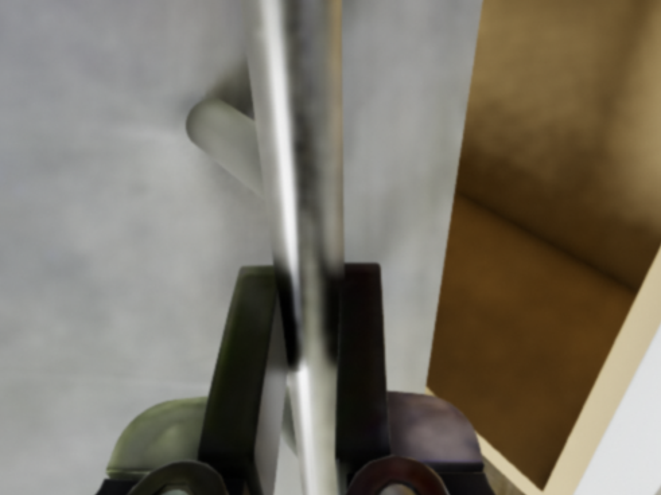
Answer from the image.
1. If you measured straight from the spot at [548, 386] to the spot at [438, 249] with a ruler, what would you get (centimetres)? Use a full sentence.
The Euclidean distance from the spot at [548, 386] to the spot at [438, 249] measures 18.7 centimeters.
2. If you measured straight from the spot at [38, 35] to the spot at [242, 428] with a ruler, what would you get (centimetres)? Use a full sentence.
The Euclidean distance from the spot at [38, 35] to the spot at [242, 428] measures 6.1 centimeters.
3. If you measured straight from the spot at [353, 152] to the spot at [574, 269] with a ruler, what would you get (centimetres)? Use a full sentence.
The Euclidean distance from the spot at [353, 152] to the spot at [574, 269] measures 32.7 centimeters.
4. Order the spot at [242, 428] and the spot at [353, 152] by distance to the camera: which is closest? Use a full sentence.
Weighing the spot at [242, 428] against the spot at [353, 152] for camera distance, the nearer is the spot at [242, 428].
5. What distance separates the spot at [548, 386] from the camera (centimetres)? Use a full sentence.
Looking through the camera, the spot at [548, 386] is about 30.4 centimeters away.
